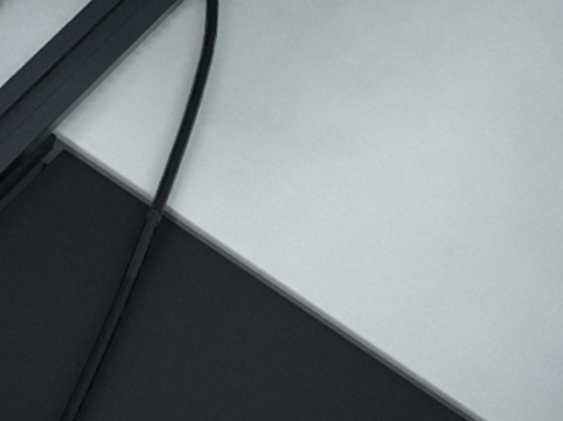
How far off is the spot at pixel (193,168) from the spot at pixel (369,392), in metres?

The distance is about 0.14 m.

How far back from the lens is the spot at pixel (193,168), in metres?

Roughly 1.51 m from the viewpoint.

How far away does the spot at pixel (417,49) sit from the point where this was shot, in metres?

1.59 m from the camera.

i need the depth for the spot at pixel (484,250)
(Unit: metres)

About 1.52 m from the camera.

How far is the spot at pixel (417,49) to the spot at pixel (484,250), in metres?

0.12 m

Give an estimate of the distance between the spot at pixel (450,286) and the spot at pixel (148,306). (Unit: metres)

Roughly 0.15 m.

